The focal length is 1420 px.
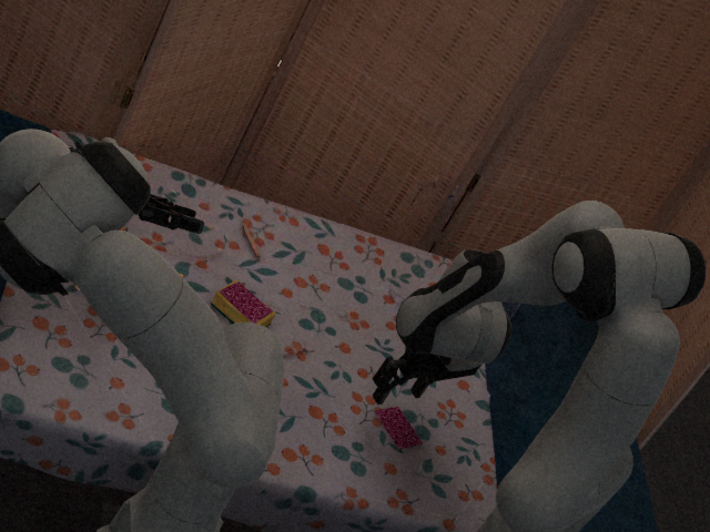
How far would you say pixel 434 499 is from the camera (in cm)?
240.9

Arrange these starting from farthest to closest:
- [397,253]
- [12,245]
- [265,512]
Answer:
[397,253] > [265,512] > [12,245]

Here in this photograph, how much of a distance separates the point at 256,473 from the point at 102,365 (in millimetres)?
608

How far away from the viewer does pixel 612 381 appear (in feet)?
6.158

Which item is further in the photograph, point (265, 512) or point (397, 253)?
point (397, 253)

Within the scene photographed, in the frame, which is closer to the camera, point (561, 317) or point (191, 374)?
point (191, 374)

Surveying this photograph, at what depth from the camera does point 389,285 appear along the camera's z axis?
9.146 feet

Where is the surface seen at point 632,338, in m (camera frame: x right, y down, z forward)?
(0.361, 0.094, 1.853)

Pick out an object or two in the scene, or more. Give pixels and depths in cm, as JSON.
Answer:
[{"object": "pink patterned rectangle", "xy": [397, 431], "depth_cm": 248.9}]

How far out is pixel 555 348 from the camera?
2869 mm

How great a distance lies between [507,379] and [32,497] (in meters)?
1.048

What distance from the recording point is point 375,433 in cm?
246.5

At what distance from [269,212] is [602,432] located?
1.066 meters

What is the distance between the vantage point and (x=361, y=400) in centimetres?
251.1

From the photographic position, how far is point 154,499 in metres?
1.949

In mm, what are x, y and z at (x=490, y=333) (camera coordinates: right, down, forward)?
(211, 104, 2216)

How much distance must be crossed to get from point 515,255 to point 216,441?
55.5cm

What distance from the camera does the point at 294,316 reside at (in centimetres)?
260.0
